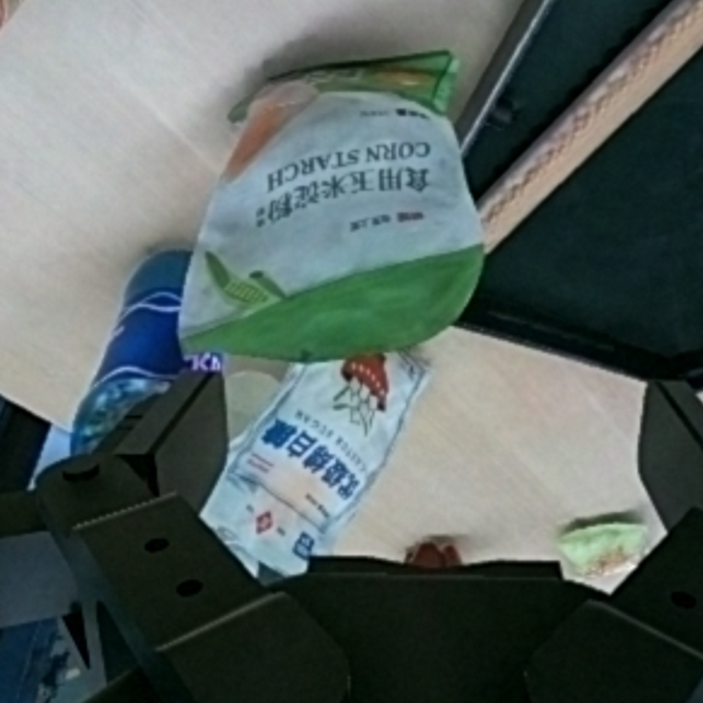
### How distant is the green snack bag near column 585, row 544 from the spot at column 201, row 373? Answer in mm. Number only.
678

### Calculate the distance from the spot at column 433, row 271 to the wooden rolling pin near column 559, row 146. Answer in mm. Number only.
164

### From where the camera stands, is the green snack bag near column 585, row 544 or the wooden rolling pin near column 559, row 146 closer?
wooden rolling pin

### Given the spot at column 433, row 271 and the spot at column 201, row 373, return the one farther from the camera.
spot at column 433, row 271

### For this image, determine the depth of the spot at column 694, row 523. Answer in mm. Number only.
83

